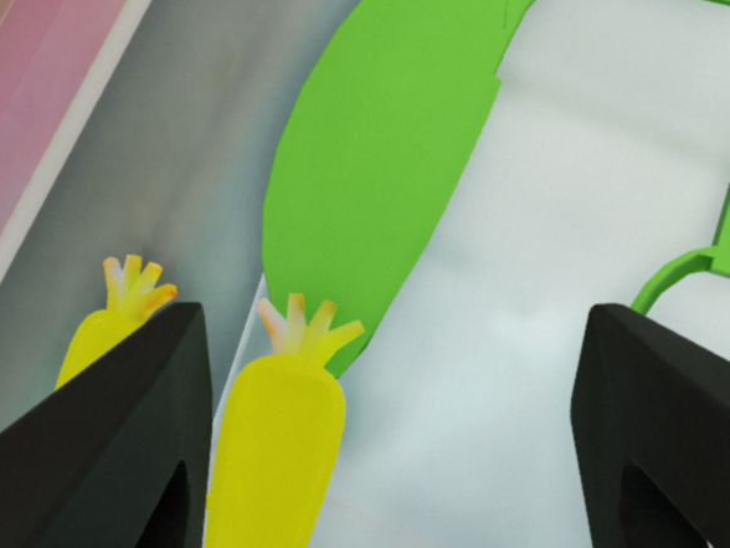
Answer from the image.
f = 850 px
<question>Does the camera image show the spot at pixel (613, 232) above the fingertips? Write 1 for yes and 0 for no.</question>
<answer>1.</answer>
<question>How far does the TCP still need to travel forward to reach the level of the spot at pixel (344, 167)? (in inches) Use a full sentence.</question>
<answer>The forward distance from the fingertips along the approach axis to the spot at pixel (344, 167) is 0.7 inches.</answer>
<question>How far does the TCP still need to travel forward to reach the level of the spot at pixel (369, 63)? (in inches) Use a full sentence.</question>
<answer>The forward distance from the fingertips along the approach axis to the spot at pixel (369, 63) is 1.0 inches.</answer>
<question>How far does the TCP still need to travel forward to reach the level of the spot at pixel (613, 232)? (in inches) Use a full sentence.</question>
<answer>The forward distance from the fingertips along the approach axis to the spot at pixel (613, 232) is 0.6 inches.</answer>
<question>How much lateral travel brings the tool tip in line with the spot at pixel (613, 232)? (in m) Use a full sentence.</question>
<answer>Relative to the jaws, the side-to-side position of the spot at pixel (613, 232) is 0.025 meters to the right.</answer>
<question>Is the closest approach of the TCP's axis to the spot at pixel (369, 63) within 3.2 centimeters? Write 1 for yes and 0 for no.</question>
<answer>1</answer>
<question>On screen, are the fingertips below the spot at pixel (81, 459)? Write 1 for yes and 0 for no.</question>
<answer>0.</answer>
